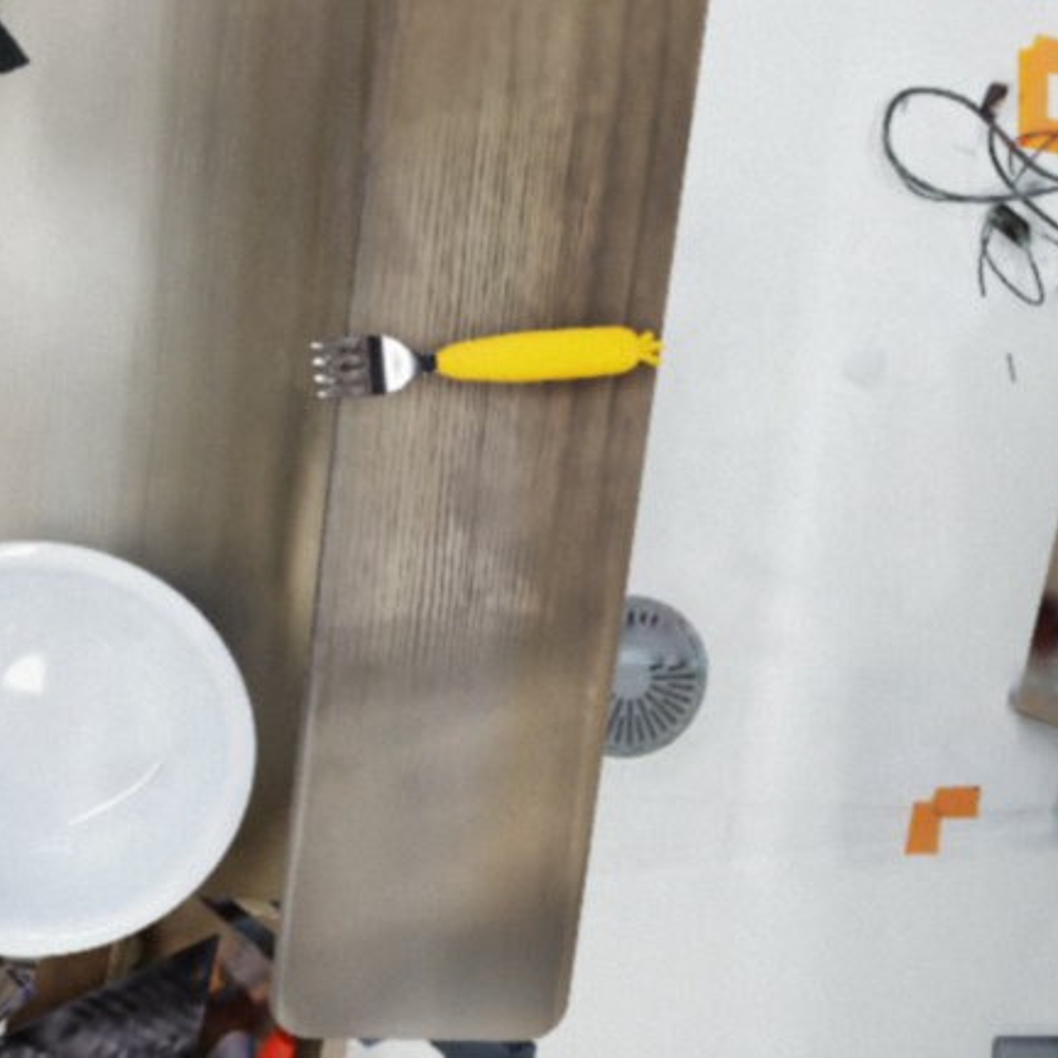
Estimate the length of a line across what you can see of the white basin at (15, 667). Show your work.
Real span: about 20.9 cm
Edge pixels: (26, 541), (26, 957)
Apparent span = 957 - 541 = 416 px
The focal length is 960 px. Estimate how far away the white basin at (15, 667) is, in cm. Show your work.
Distance = focal length * real span / apparent span = 960 * 20.9 / 416 = 48.2 cm
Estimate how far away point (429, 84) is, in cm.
41.0
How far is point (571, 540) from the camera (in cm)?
44.2
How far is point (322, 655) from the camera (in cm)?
42.7
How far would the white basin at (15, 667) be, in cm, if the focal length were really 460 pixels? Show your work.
Distance = focal length * real span / apparent span = 460 * 20.9 / 416 = 23.1 cm
